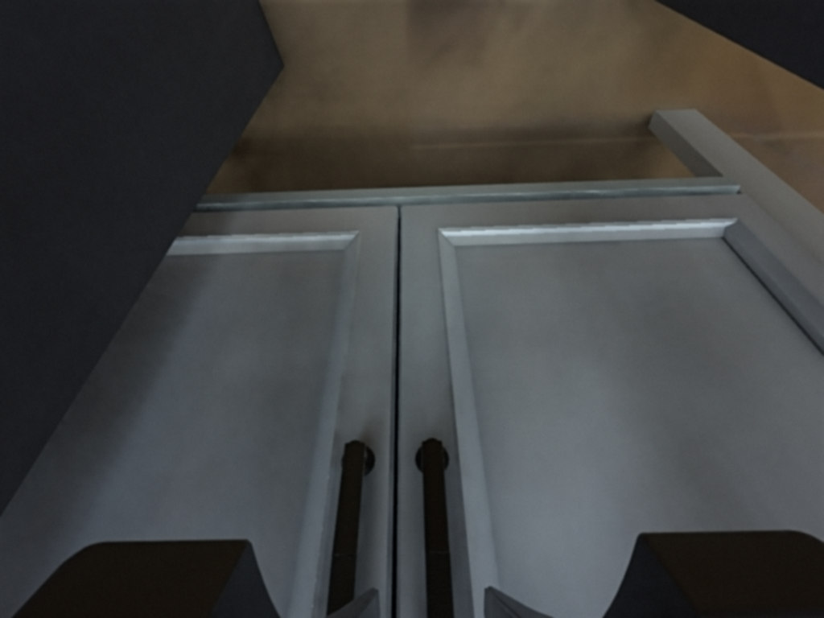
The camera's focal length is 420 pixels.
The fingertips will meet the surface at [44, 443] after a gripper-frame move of 15cm to the left, 3cm up and 3cm forward.
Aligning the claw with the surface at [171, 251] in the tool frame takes 21cm to the left and 7cm up.
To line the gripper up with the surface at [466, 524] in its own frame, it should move 2cm to the right and 2cm down.
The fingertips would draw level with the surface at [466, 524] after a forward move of 5cm.
